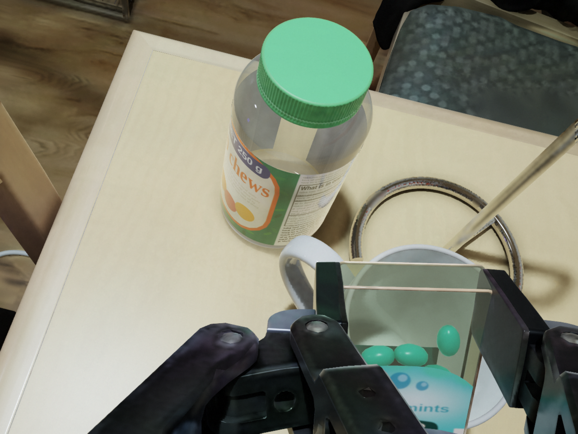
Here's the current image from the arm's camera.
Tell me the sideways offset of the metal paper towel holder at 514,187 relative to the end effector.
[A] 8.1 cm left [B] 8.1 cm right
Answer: [B]
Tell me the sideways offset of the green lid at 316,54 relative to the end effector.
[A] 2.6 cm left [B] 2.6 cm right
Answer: [A]
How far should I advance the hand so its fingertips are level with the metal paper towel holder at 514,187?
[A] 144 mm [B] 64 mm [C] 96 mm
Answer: [A]
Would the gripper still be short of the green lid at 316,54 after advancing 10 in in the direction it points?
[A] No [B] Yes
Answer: [A]
